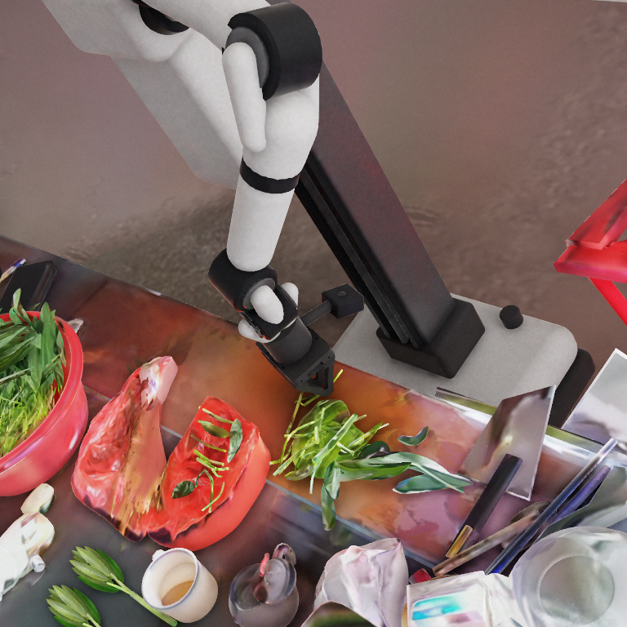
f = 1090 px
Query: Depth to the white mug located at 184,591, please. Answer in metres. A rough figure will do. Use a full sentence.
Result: From the lens, the white mug located at 184,591 is about 1.3 metres away.
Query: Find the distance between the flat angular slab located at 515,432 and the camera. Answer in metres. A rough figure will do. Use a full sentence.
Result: The depth at the flat angular slab located at 515,432 is 1.3 metres.
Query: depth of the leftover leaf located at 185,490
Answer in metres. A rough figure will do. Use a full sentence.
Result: The leftover leaf located at 185,490 has a depth from the camera of 1.4 metres.
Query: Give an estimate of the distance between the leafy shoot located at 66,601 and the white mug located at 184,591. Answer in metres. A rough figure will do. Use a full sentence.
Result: The real-world distance between the leafy shoot located at 66,601 and the white mug located at 184,591 is approximately 0.2 metres.
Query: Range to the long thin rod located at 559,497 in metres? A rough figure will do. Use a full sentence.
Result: The estimated depth of the long thin rod located at 559,497 from the camera is 1.2 metres.
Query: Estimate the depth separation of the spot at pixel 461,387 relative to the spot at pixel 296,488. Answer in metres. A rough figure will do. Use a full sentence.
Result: How much farther the spot at pixel 461,387 is than the spot at pixel 296,488 from the camera: 0.6 metres.
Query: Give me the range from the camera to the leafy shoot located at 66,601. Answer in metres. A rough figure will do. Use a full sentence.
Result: The leafy shoot located at 66,601 is at a depth of 1.4 metres.
